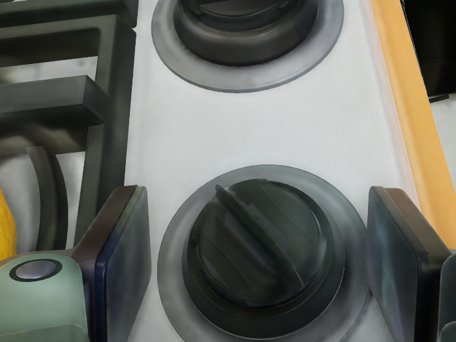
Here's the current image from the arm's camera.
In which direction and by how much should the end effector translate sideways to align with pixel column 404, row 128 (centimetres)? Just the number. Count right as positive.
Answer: +4.3
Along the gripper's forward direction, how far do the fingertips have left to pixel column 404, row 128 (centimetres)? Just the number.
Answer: 4.2
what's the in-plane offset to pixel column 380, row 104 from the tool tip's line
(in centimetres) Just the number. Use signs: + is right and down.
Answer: (+3.3, -2.3)
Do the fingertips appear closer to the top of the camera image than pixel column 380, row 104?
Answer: no
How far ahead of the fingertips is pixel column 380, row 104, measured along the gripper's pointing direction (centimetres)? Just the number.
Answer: 3.2
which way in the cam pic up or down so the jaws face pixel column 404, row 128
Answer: up
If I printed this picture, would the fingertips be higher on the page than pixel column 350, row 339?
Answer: yes
